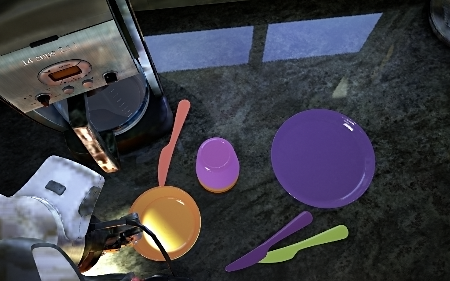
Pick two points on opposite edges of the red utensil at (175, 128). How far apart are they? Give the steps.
Physical size ≈ 16.5 cm
Opposite edges: (158, 180), (185, 99)
Apparent size = √((185 - 158)² + (180 - 99)²) = 85 px
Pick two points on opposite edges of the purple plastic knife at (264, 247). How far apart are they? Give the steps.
Physical size ≈ 16.5 cm
Opposite edges: (233, 270), (311, 214)
Apparent size = √((311 - 233)² + (270 - 214)²) = 96 px
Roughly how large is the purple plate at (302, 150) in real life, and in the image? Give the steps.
Physical size ≈ 18.7 cm
Opposite edges: (271, 158), (375, 158)
Apparent size = 375 - 271 = 104 px
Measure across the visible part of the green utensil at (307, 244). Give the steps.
Physical size ≈ 16.1 cm
Opposite edges: (260, 262), (348, 229)
Apparent size = √((348 - 260)² + (262 - 229)²) = 94 px
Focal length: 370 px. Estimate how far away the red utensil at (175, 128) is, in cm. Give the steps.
Depth = focal length × physical size / apparent size = 370 × 16.5 / 85 = 71.8 cm
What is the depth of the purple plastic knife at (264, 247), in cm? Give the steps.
Depth = focal length × physical size / apparent size = 370 × 16.5 / 96 = 63.6 cm
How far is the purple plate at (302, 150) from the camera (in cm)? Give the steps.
Depth = focal length × physical size / apparent size = 370 × 18.7 / 104 = 66.5 cm
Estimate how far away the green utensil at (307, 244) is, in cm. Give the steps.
Depth = focal length × physical size / apparent size = 370 × 16.1 / 94 = 63.4 cm
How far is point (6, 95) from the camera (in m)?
0.427
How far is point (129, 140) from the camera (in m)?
0.665
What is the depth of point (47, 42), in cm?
38.1
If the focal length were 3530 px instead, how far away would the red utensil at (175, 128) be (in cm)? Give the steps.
Depth = focal length × physical size / apparent size = 3530 × 16.5 / 85 = 685.2 cm
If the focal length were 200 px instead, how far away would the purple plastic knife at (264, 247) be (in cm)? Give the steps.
Depth = focal length × physical size / apparent size = 200 × 16.5 / 96 = 34.4 cm
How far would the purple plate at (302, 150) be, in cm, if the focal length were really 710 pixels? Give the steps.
Depth = focal length × physical size / apparent size = 710 × 18.7 / 104 = 127.7 cm
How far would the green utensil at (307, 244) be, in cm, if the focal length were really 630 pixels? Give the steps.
Depth = focal length × physical size / apparent size = 630 × 16.1 / 94 = 107.9 cm
